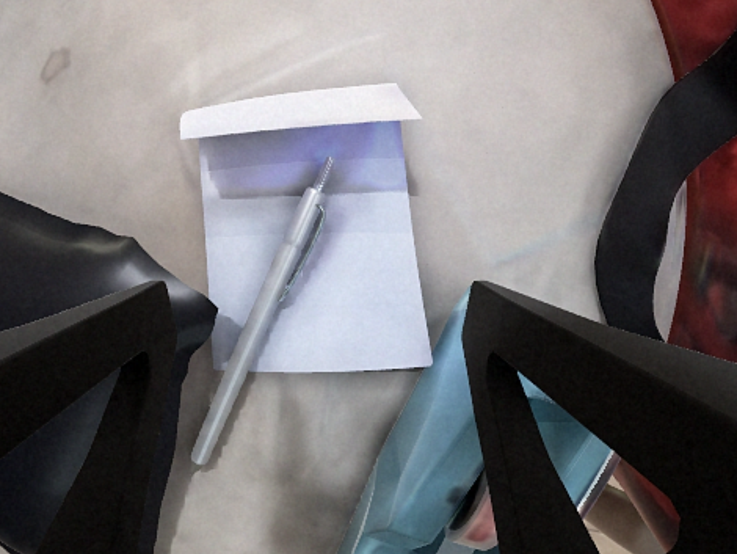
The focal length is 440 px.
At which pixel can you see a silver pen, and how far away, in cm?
(273, 278), 16.8 cm

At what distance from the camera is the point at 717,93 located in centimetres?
14.4

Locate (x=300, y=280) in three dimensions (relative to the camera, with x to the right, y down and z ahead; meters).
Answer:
(-0.027, 0.001, 0.177)

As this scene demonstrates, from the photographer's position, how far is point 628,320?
0.163 metres

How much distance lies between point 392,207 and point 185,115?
90 millimetres

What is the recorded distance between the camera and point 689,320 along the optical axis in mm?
196

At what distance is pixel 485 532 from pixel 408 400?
0.067 meters

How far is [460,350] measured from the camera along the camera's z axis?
0.141m

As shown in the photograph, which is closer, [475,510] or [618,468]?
[475,510]

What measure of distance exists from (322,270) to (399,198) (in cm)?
4.2

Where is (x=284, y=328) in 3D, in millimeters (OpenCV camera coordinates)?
(-34, 22, 179)

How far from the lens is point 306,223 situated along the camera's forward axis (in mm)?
166

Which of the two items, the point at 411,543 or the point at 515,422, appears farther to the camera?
the point at 411,543

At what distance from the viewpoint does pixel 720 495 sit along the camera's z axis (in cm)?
2.4

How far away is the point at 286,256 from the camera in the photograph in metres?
0.167

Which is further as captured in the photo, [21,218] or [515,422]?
[21,218]

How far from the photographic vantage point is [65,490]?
0.147m

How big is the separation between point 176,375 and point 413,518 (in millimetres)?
101
